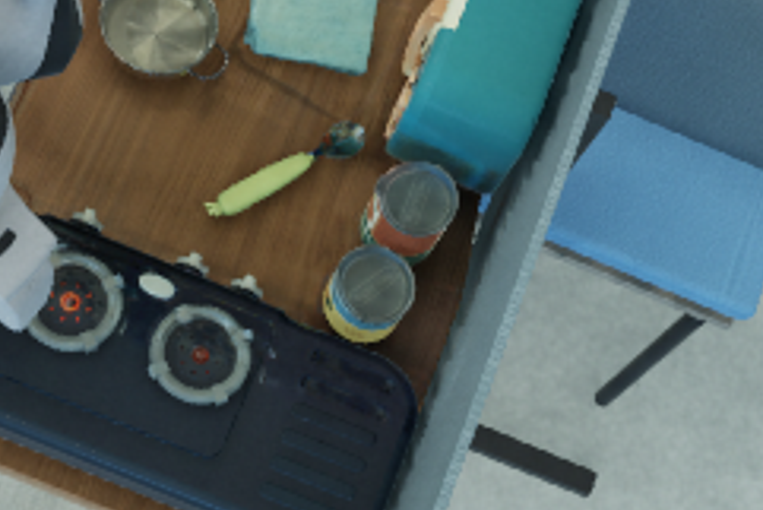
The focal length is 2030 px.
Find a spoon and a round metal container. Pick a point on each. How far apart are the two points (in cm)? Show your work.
Spoon: at (346, 134), depth ≈ 172.7 cm
Round metal container: at (178, 26), depth ≈ 173.7 cm
Difference in the image plane ≈ 17.1 cm
Depth difference = 173.7 - 172.7 = 1.0 cm
Total distance = √(difference in the image plane² + depth difference²) = √(17.1² + 1.0²) = 17.1 cm
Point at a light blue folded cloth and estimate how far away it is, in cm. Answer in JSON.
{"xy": [330, 30], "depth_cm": 175.7}
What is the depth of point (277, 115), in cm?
173.1
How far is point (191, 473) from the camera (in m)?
1.57
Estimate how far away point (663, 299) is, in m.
2.04
